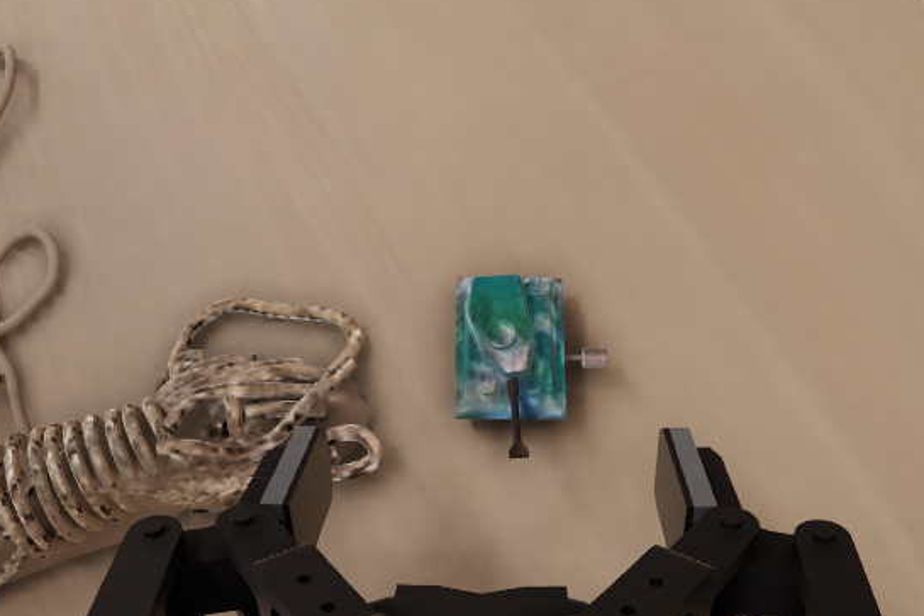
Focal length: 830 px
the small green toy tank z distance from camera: 251 mm.
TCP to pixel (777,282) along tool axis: 89 mm.
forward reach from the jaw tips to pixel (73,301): 84 mm.
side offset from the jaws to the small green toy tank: 9 mm right.
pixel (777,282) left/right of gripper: Right.
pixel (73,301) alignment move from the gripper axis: 163 mm left; 9 mm up.
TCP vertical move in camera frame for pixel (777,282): Up.
